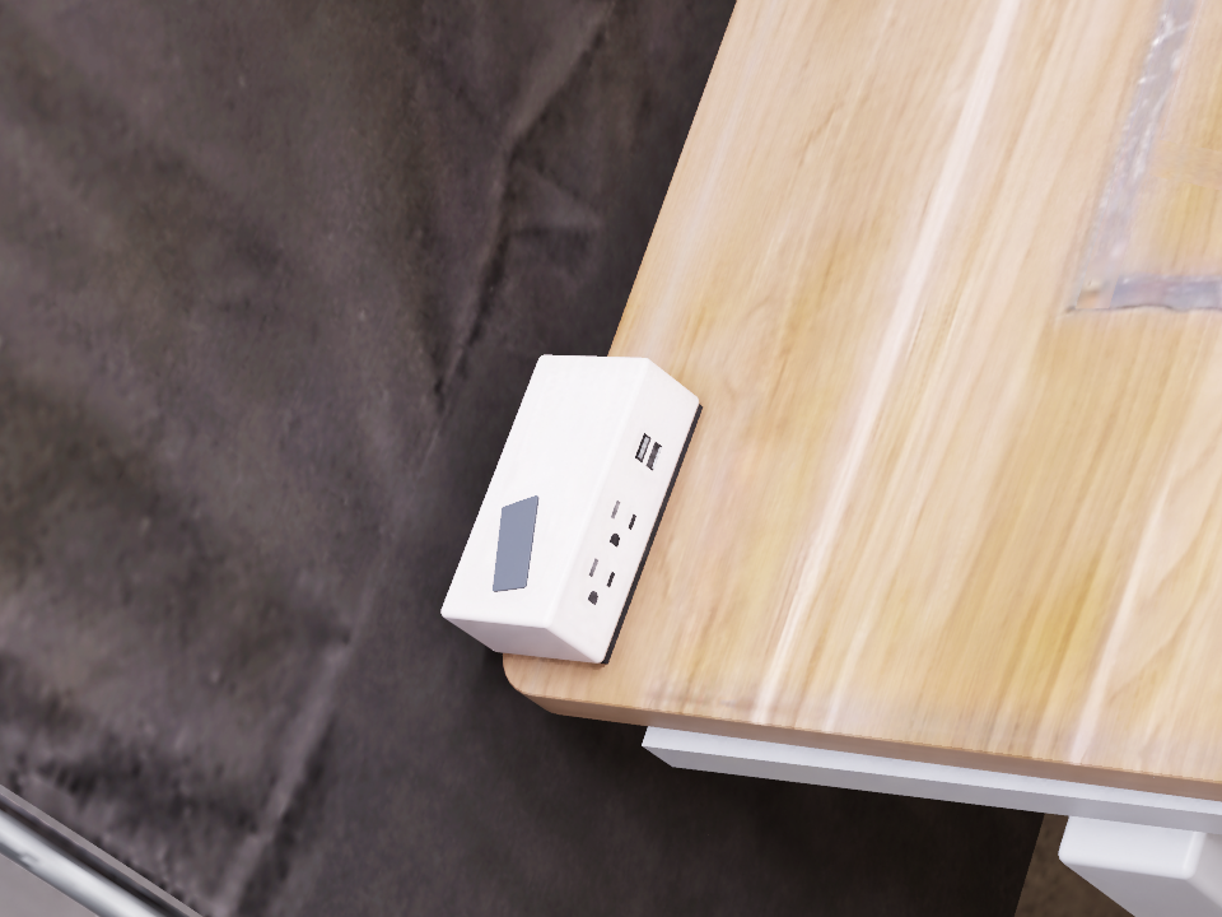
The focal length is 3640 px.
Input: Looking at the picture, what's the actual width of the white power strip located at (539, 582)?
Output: That'd be about 8 centimeters.
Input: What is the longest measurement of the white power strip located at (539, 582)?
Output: About 15 centimeters, I think.
